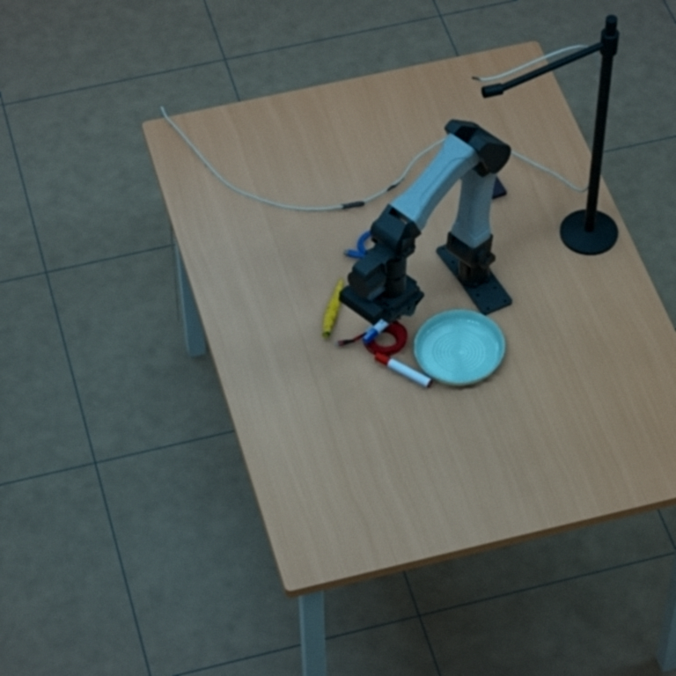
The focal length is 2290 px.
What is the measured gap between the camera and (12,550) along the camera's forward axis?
513.4 cm

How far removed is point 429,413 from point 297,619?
79.0cm

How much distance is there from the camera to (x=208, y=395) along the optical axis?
5399 mm

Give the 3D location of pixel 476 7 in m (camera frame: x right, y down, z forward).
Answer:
(0.376, -0.897, 6.212)

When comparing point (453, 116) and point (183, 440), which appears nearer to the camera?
point (453, 116)

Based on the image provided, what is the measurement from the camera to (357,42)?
6.134 m

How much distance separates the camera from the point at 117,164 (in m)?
5.869

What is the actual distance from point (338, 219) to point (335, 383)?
0.428 m

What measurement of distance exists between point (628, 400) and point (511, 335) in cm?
27.2

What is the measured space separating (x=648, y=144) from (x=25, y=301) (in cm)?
164.1

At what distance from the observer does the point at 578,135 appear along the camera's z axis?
488.9 cm

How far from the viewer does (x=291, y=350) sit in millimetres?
4536

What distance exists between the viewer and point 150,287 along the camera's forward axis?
5610 mm

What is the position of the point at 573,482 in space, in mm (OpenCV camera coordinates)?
(445, 274, 4326)

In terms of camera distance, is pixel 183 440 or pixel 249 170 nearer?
pixel 249 170

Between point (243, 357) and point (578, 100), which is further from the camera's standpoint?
point (578, 100)

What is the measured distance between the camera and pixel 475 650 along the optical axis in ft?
16.258
